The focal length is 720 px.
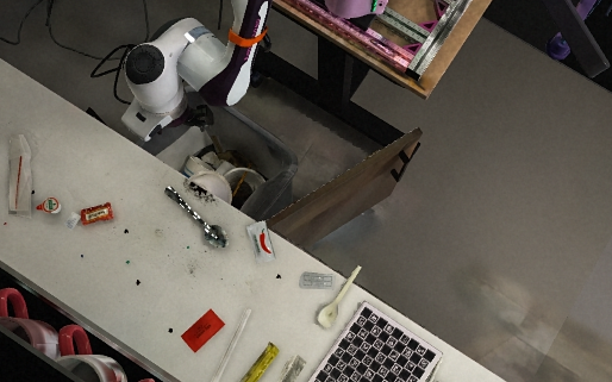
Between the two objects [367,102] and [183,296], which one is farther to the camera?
[367,102]

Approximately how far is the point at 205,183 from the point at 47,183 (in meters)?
0.496

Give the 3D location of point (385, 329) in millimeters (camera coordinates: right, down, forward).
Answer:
(165, 288, 1495)

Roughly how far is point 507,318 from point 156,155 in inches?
49.58

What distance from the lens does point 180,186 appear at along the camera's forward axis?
159.8 cm

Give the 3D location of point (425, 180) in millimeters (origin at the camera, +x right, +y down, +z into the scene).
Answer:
(415, -37, 2477)

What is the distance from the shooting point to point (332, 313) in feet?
5.028

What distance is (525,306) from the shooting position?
2.380 m

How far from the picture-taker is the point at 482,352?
7.710 feet

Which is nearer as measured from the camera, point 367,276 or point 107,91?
point 367,276

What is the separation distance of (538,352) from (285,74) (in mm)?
1255

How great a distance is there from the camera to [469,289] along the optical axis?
239.5 centimetres

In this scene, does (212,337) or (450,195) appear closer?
(212,337)

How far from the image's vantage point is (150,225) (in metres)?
1.581

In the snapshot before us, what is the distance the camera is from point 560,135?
250.4 cm

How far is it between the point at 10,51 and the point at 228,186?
1.104 meters

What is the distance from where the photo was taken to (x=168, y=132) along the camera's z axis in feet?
6.648
